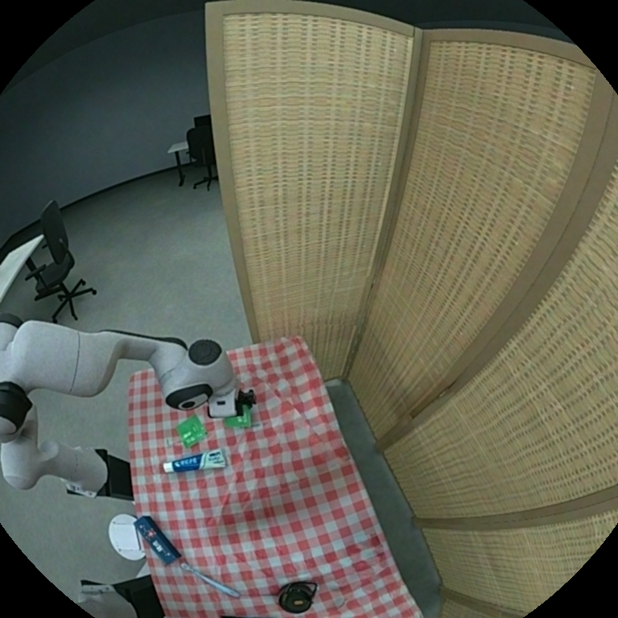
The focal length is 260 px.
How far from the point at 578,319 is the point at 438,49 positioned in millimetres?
646

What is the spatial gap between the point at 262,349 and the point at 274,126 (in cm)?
73.1

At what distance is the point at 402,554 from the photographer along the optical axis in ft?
2.884

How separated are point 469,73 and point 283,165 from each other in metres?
0.490

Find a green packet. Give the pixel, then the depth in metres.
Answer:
(193, 431), 0.706 metres

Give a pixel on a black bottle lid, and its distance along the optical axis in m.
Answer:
(295,592), 0.367 m

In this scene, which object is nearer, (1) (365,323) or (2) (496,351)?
(2) (496,351)

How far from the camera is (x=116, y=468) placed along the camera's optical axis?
1.991ft

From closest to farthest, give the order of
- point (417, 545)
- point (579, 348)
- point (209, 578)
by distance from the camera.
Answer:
point (579, 348) → point (209, 578) → point (417, 545)

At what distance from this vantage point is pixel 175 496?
1.835 ft

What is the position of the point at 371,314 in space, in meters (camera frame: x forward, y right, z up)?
(1.082, 0.266, -0.022)

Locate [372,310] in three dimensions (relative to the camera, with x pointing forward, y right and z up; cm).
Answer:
(105.9, 26.7, -0.5)

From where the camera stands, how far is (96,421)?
50.42 inches

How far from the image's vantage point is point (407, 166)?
24.23 inches

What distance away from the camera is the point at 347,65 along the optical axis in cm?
39.2

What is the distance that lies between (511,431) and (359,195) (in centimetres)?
75.4

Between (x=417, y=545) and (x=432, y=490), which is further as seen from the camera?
(x=417, y=545)

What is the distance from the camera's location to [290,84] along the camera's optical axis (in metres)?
0.405

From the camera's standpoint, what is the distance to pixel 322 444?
711mm

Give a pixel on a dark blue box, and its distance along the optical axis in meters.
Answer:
[150, 526], 0.449 meters
